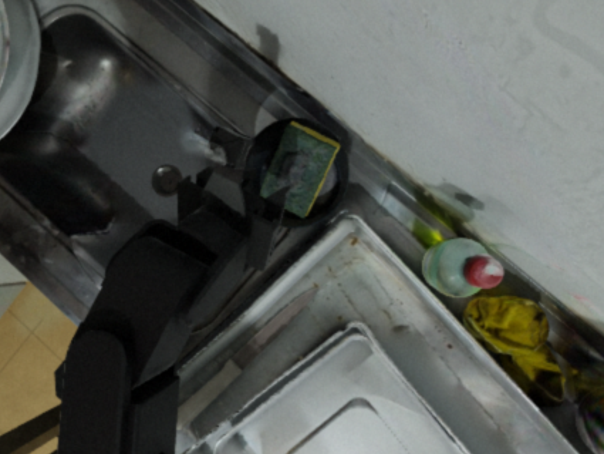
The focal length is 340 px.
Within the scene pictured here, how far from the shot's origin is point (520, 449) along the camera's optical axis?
41.8 cm

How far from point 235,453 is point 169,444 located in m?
0.212

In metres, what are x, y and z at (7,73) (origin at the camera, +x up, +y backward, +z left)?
(0.242, -0.588, 0.461)

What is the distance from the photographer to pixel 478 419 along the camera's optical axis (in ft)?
1.406

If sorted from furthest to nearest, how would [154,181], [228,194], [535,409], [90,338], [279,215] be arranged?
[154,181], [535,409], [279,215], [228,194], [90,338]

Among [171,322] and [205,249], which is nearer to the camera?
[171,322]

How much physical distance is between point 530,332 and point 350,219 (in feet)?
0.894

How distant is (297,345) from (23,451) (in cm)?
77.3

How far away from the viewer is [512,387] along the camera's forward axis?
407 mm

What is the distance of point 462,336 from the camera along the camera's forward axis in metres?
0.427

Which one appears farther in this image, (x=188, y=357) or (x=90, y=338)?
(x=188, y=357)

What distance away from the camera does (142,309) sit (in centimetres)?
24.7

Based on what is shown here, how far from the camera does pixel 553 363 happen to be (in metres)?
0.420

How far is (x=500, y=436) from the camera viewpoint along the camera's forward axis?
1.386 feet

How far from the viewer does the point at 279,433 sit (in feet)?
1.492

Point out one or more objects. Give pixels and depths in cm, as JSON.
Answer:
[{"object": "green bottle", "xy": [435, 268], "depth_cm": 34.9}]

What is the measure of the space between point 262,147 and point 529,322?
1.383 feet

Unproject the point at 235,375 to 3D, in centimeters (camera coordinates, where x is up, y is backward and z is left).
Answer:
(-20.4, -46.2, 8.9)
